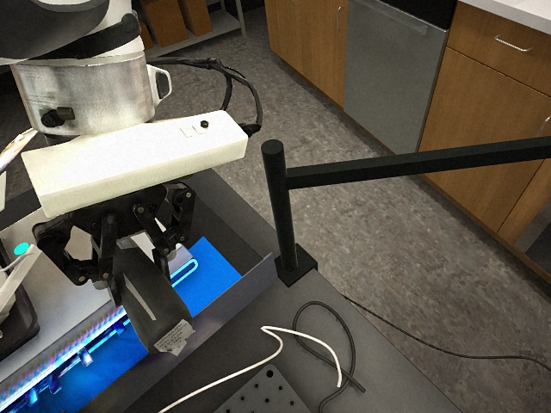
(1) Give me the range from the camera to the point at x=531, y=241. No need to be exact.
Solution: 121 cm.
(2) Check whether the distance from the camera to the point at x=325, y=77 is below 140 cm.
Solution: No.
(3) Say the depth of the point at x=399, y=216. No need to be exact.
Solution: 161 cm.
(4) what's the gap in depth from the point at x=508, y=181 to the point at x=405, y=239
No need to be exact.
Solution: 32 cm.
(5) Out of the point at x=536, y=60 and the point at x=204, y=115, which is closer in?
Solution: The point at x=204, y=115.
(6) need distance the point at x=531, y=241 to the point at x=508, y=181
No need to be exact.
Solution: 22 cm.
